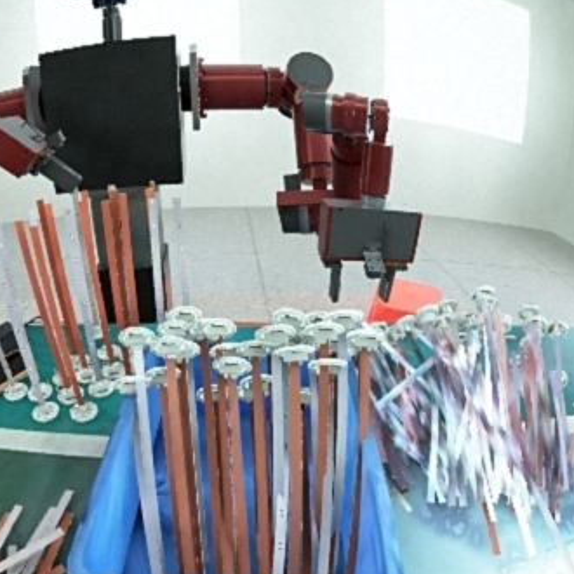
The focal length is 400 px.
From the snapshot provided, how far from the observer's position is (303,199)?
742mm

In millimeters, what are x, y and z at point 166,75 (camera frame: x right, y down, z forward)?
(-213, -425, 704)

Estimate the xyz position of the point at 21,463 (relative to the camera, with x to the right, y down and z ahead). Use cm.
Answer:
(-34.2, 22.9, 41.0)

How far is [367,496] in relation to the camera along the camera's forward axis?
1.102ft

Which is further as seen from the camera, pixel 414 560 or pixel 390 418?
pixel 390 418

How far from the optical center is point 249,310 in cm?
228.5

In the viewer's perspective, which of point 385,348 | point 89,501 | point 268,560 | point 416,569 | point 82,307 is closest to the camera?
point 89,501

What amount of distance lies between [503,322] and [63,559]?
0.671 meters

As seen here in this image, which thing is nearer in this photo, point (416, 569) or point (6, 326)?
point (416, 569)

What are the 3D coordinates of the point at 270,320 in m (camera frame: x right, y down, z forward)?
(-0.090, 0.184, 2.202)

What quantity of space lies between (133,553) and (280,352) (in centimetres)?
26.7

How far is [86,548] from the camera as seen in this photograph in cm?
23.4

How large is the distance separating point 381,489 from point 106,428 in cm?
37.9

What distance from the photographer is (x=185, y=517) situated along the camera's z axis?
1.058ft

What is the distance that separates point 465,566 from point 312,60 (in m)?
0.881

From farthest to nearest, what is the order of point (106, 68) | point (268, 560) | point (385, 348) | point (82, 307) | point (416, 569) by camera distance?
point (106, 68)
point (385, 348)
point (82, 307)
point (416, 569)
point (268, 560)

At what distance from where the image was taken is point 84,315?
504 mm

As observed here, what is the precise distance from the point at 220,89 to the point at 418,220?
480 mm

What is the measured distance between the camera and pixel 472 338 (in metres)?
0.584

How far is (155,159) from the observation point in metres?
0.775

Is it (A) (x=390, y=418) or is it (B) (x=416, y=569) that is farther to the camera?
(A) (x=390, y=418)

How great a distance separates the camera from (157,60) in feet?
2.251

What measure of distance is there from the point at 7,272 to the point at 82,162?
1.259 ft
